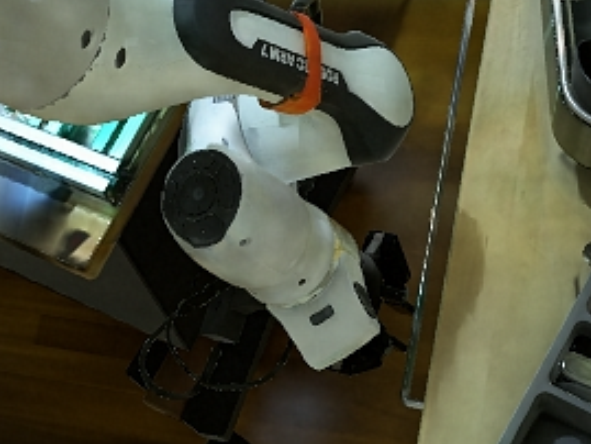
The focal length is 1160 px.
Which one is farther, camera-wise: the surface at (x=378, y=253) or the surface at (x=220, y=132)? The surface at (x=378, y=253)
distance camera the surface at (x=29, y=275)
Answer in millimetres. ~1868 millimeters
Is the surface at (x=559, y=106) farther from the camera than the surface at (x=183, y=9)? Yes
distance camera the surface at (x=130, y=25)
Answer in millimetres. ~701 millimeters
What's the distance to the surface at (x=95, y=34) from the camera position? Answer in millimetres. ~676 millimeters
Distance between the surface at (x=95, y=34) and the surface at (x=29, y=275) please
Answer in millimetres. ~1250 millimeters
